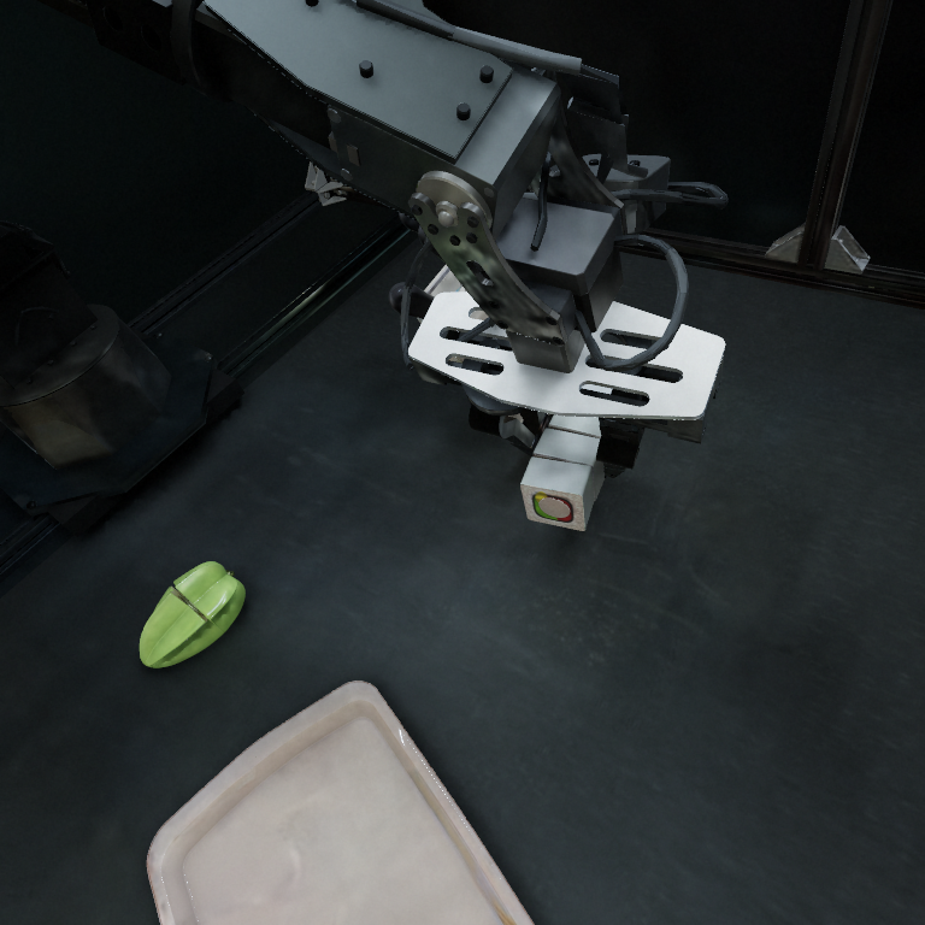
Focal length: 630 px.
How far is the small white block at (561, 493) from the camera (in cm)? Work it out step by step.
Physical size ≈ 4.6 cm
Endpoints: (520, 487), (593, 499)
Size in pixels = √((593 − 520)² + (499 − 487)²) = 74 px
Depth = focal length × physical size / size in pixels = 630 × 4.6 / 74 = 39.2 cm
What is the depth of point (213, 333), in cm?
69.5
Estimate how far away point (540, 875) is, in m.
0.311
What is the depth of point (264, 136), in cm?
76.0
